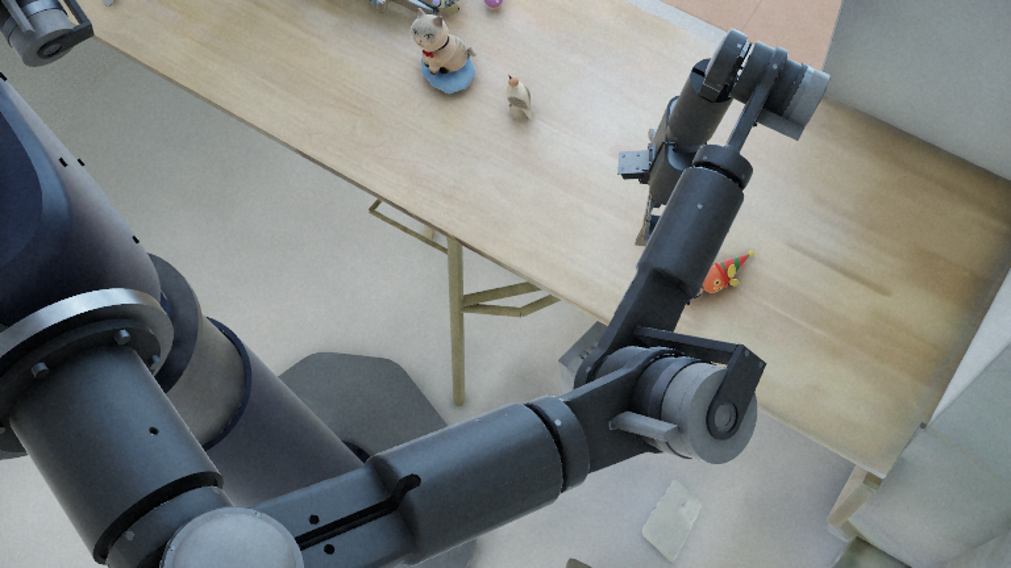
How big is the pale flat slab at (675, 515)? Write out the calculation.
Physical size ≈ 11.1 cm
Opposite edges: (655, 548), (690, 493)
Size in pixels = √((690 - 655)² + (548 - 493)²) = 65 px
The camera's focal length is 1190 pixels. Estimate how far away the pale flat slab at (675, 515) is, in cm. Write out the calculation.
Depth = focal length · physical size / size in pixels = 1190 · 11.1 / 65 = 203.2 cm
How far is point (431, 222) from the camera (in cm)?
148.8
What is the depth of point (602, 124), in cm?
151.4
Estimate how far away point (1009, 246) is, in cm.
140.6
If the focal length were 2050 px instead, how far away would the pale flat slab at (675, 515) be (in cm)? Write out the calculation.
Depth = focal length · physical size / size in pixels = 2050 · 11.1 / 65 = 350.1 cm
